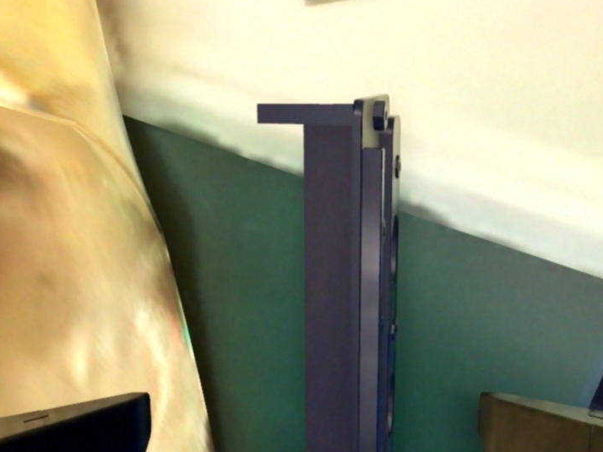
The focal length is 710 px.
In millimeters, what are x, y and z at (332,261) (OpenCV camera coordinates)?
(10, 12, 232)

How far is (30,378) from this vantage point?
0.263 m

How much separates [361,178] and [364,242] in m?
0.016

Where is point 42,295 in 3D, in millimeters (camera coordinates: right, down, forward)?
(-92, 25, 252)

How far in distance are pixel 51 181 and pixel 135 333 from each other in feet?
0.193

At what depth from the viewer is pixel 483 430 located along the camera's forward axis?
16.2 cm

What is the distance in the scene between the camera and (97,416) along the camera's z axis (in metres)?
0.132

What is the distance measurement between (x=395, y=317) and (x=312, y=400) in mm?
45

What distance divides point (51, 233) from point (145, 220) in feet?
0.174

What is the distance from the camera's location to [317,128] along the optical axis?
0.224 metres

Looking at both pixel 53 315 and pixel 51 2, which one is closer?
pixel 51 2

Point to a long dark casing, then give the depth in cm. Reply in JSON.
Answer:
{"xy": [360, 168], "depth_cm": 17.6}

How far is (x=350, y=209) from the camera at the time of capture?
227 mm

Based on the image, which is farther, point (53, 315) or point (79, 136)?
point (53, 315)

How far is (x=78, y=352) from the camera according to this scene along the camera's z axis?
0.252 m

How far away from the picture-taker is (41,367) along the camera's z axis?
0.853 feet

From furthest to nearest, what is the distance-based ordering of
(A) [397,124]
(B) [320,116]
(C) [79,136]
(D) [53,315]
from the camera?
(D) [53,315] > (C) [79,136] > (A) [397,124] > (B) [320,116]

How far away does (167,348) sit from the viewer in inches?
9.05
